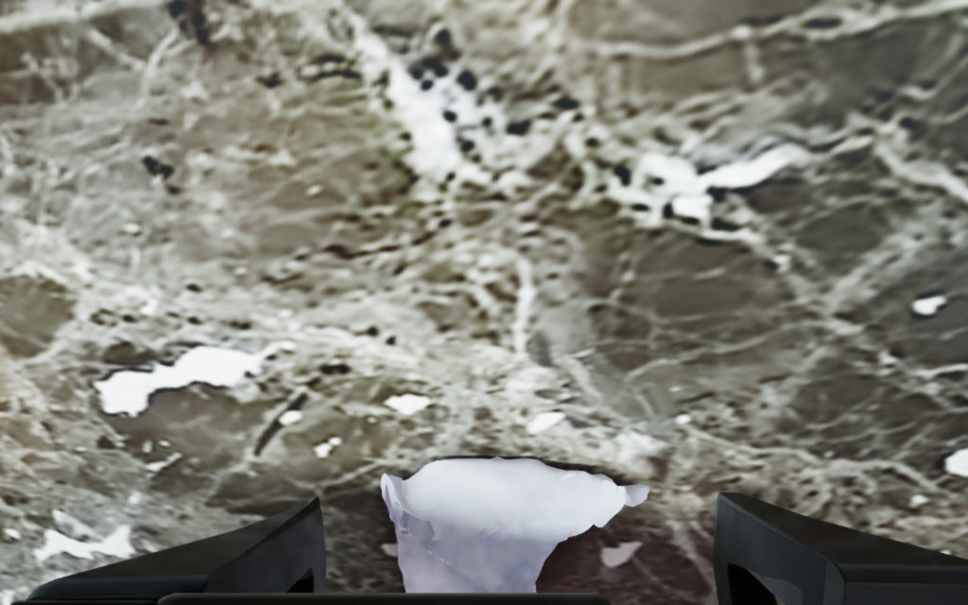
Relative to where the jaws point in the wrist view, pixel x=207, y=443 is 0.6 inches up.
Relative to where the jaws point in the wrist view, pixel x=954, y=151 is 2.8 inches up.
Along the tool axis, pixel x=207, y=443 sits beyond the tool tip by 0.4 inches.
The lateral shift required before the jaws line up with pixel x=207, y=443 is 2.2 inches to the left.
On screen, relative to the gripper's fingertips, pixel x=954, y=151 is higher.
